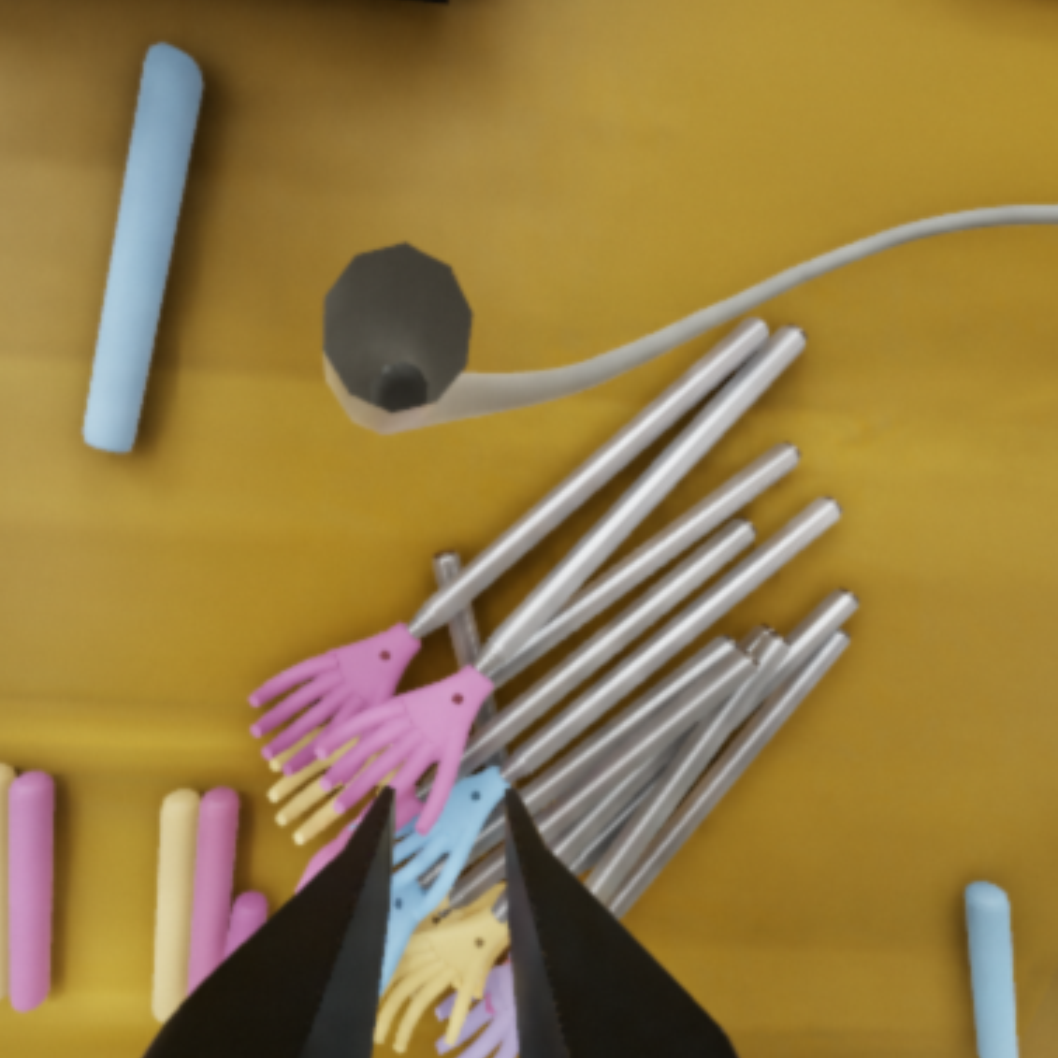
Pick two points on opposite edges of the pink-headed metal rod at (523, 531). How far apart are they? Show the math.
Real size ≈ 17.9 cm
Opposite edges: (315, 701), (768, 331)
Apparent size = √((768 − 315)² + (701 − 331)²) = 585 px
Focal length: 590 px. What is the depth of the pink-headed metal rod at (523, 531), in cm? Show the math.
Depth = focal length × real size ÷ apparent size = 590 × 17.9 ÷ 585 = 18.1 cm
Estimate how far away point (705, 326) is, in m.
0.116
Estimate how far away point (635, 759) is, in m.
0.193
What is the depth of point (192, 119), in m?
0.154
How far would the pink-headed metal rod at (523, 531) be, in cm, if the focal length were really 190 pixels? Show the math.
Depth = focal length × real size ÷ apparent size = 190 × 17.9 ÷ 585 = 5.8 cm
